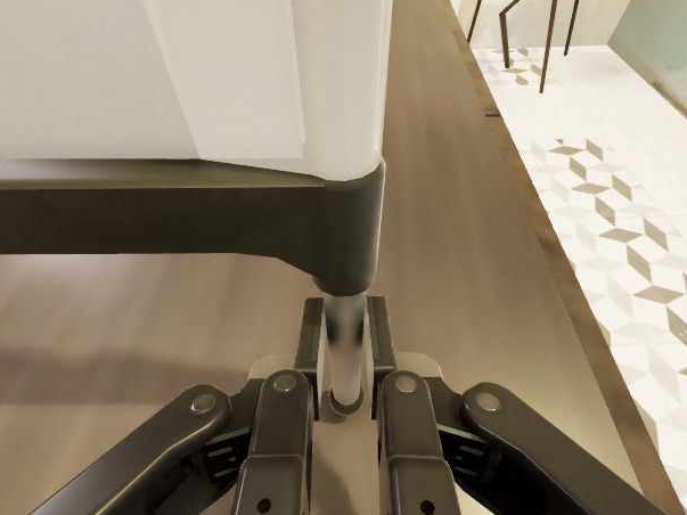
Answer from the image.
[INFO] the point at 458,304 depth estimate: 9.2 in
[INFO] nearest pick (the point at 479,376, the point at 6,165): the point at 6,165
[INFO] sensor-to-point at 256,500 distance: 2.3 in
